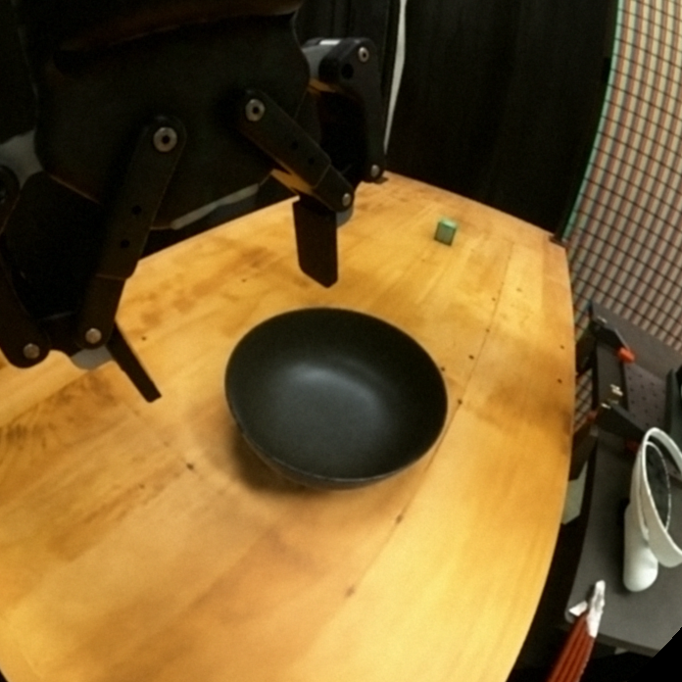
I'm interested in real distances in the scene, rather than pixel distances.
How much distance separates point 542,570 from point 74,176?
36.8 centimetres

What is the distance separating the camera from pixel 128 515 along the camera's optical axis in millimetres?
208

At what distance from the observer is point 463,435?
324 millimetres

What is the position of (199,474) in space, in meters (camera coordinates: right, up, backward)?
(-0.106, -0.108, -0.250)

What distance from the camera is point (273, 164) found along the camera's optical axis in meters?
0.10

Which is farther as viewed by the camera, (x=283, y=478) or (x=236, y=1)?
(x=283, y=478)

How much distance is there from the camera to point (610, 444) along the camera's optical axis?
12.36 inches

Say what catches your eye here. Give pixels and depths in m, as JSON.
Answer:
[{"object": "bowl", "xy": [284, 399], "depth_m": 0.314}, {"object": "controller", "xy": [648, 475], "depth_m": 0.232}]

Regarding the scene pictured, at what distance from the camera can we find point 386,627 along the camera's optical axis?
0.19 m

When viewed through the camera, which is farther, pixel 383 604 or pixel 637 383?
pixel 637 383

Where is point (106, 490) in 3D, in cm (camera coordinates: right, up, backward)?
(-17.4, -12.4, -21.6)

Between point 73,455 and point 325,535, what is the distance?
0.21 meters

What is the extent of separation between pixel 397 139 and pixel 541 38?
22.09 inches

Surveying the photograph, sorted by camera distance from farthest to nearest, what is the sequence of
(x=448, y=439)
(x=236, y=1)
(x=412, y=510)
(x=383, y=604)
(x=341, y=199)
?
(x=448, y=439)
(x=412, y=510)
(x=383, y=604)
(x=341, y=199)
(x=236, y=1)

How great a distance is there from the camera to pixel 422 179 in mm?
996

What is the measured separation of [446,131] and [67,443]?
1108mm

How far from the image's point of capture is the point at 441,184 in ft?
3.28

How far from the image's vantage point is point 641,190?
74.7cm
